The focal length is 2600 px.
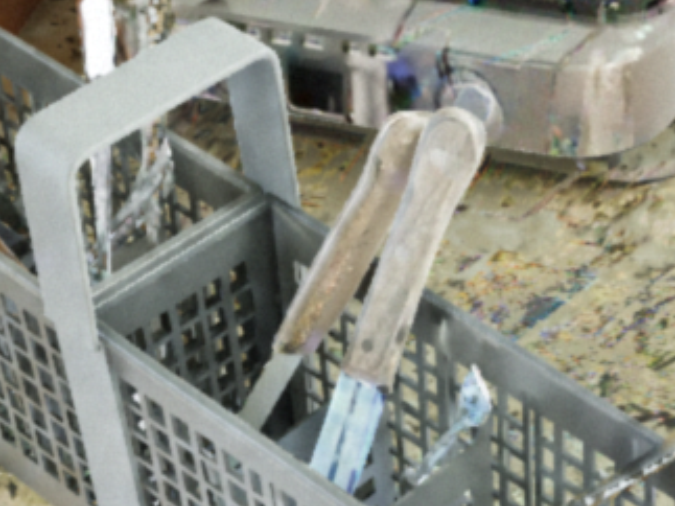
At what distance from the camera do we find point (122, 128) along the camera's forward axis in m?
0.903

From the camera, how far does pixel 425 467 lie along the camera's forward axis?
96.5cm

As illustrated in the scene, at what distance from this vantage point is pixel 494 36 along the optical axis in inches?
45.95

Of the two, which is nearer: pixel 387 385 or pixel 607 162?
pixel 387 385

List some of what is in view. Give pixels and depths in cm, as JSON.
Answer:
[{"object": "knife", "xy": [339, 463], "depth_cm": 96.5}]

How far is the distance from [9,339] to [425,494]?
0.605 ft

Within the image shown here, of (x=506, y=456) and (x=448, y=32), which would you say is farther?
(x=448, y=32)

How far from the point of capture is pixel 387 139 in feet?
3.019

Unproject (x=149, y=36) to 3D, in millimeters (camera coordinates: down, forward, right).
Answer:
(-84, 1006, -73)

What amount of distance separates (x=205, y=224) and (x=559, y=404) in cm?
15.9

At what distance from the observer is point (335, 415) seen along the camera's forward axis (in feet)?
3.159

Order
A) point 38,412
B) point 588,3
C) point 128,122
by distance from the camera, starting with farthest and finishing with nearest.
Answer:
point 588,3, point 38,412, point 128,122

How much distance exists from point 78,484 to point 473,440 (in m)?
0.181

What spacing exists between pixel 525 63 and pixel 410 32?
57 millimetres

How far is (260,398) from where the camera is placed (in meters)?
0.993

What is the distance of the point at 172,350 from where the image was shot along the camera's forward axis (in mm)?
1004

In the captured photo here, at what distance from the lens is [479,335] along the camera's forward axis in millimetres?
930

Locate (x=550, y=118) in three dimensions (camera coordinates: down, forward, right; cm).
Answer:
(-6.0, 116.4, 9.6)
